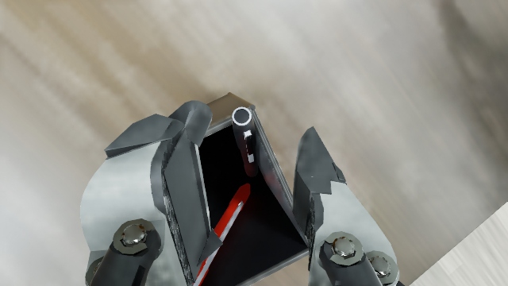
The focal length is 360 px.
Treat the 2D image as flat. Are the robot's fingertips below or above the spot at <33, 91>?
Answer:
Below.
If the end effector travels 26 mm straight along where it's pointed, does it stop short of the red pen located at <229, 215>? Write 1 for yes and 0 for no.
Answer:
1
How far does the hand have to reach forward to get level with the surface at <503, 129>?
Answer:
156 mm.
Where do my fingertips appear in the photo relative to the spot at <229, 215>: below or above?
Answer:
Above.
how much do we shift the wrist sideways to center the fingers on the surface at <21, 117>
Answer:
171 mm left.
